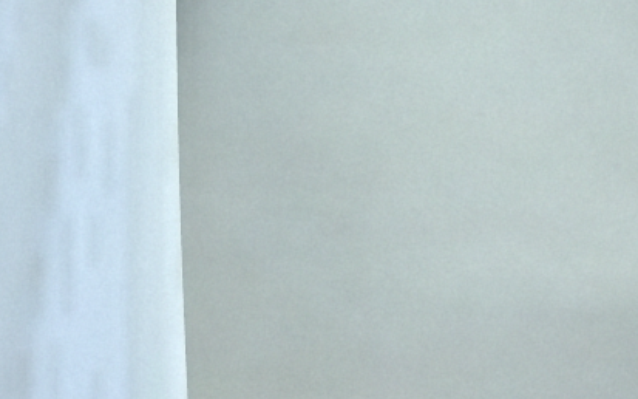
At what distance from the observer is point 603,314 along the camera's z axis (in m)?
0.195

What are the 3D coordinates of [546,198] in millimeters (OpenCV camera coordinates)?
(33, 0, 181)

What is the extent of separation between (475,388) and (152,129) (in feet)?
0.380

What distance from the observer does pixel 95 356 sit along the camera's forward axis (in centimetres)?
7.1

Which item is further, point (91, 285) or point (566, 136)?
point (566, 136)

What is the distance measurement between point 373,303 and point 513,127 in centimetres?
3.7

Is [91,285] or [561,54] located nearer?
[91,285]

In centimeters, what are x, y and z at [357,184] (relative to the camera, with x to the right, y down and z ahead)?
(0.5, -0.2, 17.8)

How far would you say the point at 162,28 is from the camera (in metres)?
0.120

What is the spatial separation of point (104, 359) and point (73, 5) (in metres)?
0.034

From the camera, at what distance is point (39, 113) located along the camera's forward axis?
0.265ft

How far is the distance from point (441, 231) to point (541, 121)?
0.023m

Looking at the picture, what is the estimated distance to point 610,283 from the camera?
191 mm

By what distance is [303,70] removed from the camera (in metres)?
0.166

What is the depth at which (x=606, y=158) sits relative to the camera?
0.177 meters

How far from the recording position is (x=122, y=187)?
0.288ft

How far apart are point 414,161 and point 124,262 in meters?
0.098

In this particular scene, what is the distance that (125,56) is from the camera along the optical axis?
0.101 metres

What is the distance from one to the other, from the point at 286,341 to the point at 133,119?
0.104 metres

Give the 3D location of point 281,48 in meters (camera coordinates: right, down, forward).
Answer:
(-0.005, -0.020, 0.164)
